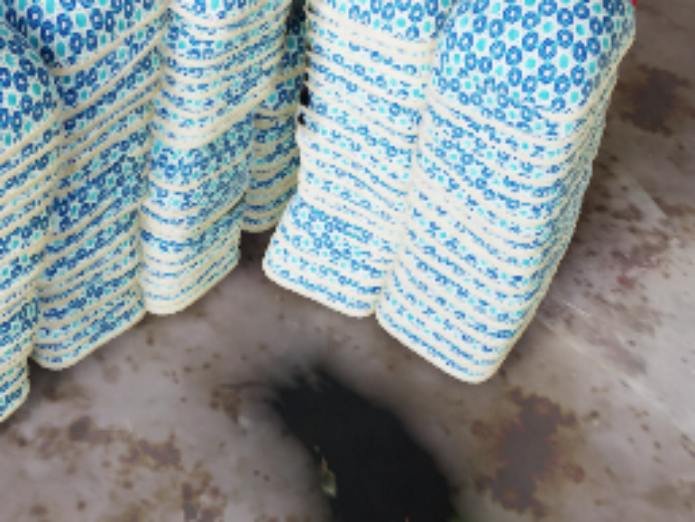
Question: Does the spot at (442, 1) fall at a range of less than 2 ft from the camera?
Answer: no

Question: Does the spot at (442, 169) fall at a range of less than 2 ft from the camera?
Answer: no

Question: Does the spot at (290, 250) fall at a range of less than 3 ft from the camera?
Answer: no

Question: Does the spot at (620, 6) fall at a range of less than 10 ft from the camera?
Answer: yes

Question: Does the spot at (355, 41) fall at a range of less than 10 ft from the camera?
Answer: yes

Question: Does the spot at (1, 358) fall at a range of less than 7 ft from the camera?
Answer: yes

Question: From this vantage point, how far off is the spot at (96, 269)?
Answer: ~5.8 ft

